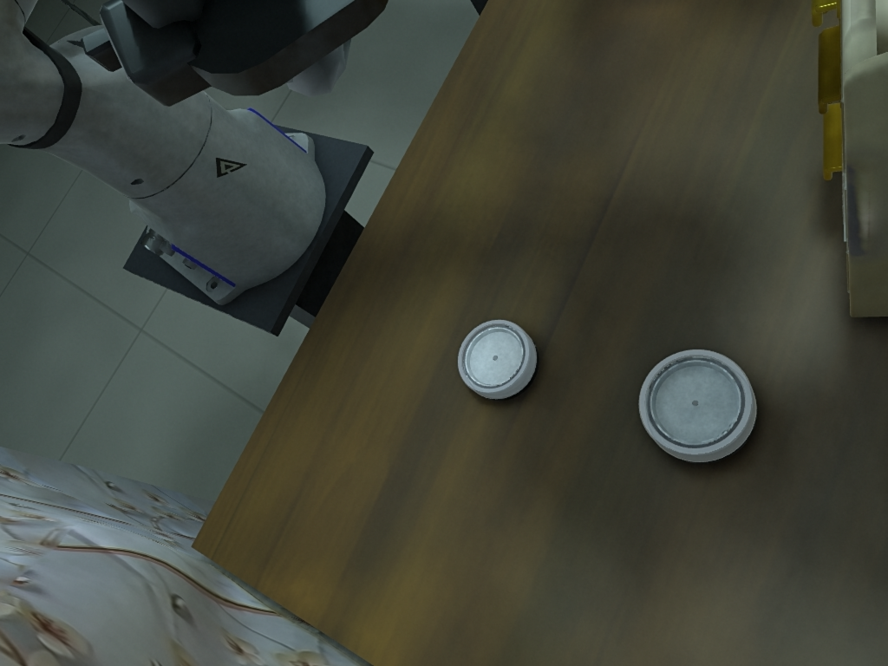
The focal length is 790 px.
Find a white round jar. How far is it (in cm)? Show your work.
Pixel: (708, 427)
Opposite edges: (672, 354), (724, 459)
Apparent size = √((724 − 672)² + (459 − 354)²) = 117 px
Physical size ≈ 7.4 cm
Distance from the camera = focal length × physical size ÷ apparent size = 790 × 7.4 ÷ 117 = 50.0 cm
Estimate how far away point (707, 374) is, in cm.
51.7
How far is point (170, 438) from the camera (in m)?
1.76
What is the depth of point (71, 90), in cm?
53.2
